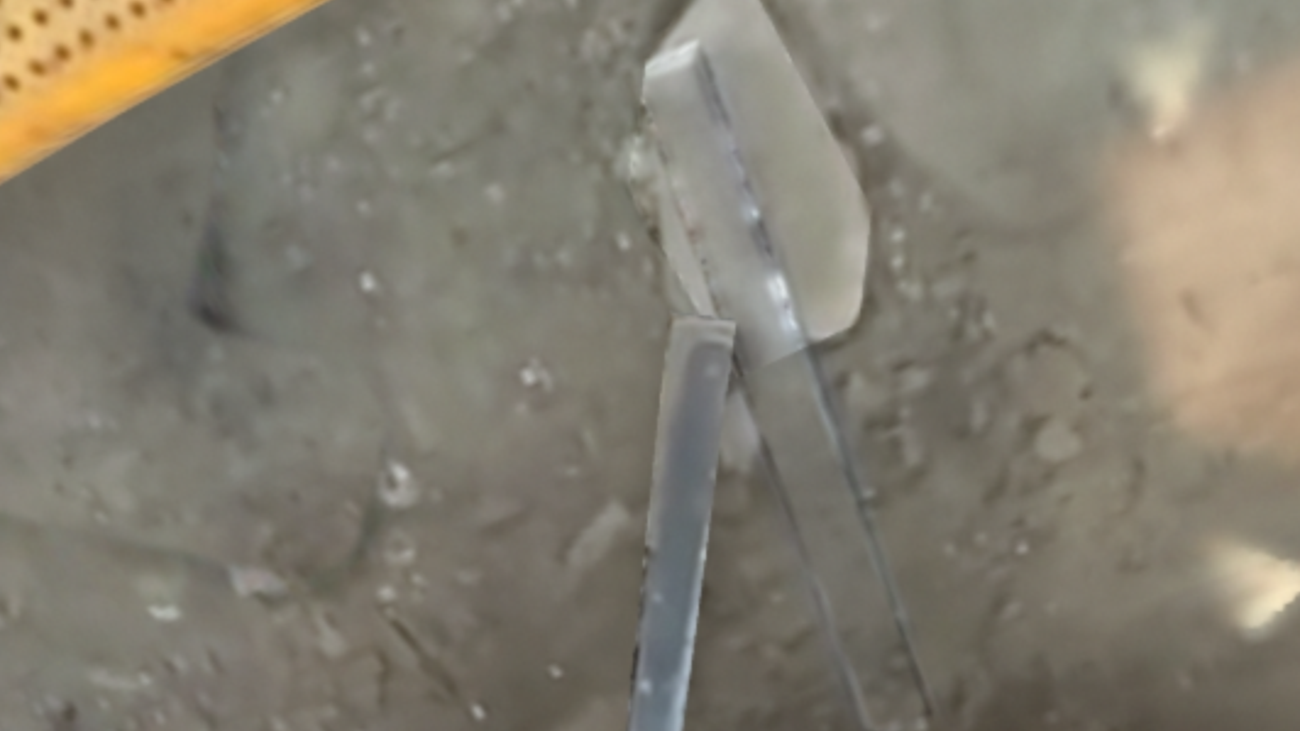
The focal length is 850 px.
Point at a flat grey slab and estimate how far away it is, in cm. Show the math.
Location: (731, 111)
Opposite edges: (662, 35), (824, 337)
Size in pixels = sqrt((824 - 662)**2 + (337 - 35)**2) = 343 px
True size ~ 5.5 cm
Distance = focal length * true size / size in pixels = 850 * 5.5 / 343 = 13.6 cm
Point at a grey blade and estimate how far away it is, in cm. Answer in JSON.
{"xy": [653, 722], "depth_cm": 17.1}
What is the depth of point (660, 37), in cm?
13.4
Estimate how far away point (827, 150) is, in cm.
13.7
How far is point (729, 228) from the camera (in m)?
0.14
